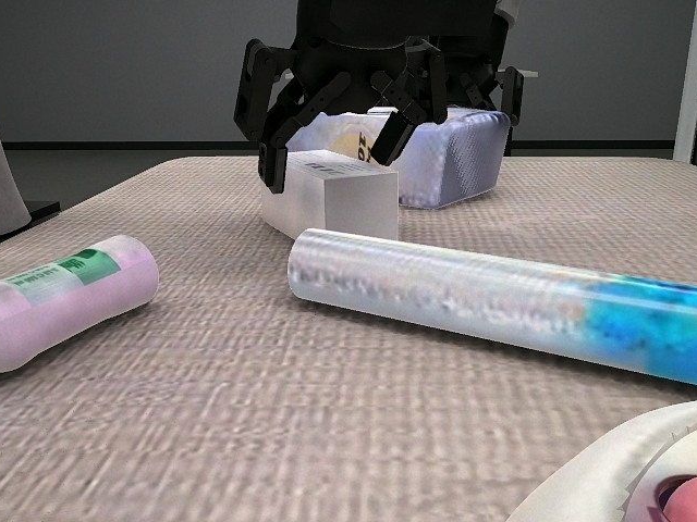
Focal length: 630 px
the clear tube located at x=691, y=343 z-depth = 25.8 cm.
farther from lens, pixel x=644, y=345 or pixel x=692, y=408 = Pixel x=644, y=345.
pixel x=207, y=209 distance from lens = 60.4 cm.
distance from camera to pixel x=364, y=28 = 32.7 cm.
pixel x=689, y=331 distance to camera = 25.8 cm.
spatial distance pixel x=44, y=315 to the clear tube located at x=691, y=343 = 28.5 cm.
